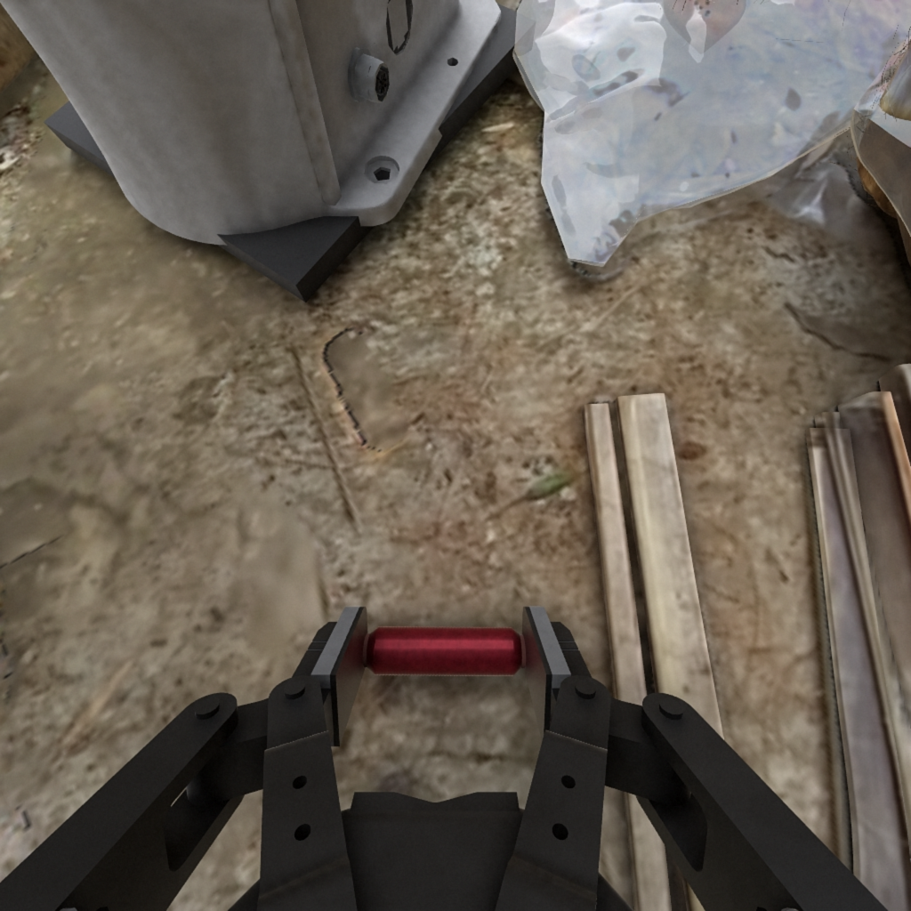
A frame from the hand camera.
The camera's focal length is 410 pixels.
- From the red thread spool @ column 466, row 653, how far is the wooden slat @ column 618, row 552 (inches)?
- about 2.8in
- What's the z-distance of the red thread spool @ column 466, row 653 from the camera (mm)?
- about 138mm
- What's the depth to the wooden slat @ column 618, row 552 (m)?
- about 0.164m
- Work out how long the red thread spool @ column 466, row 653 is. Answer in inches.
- about 2.2in
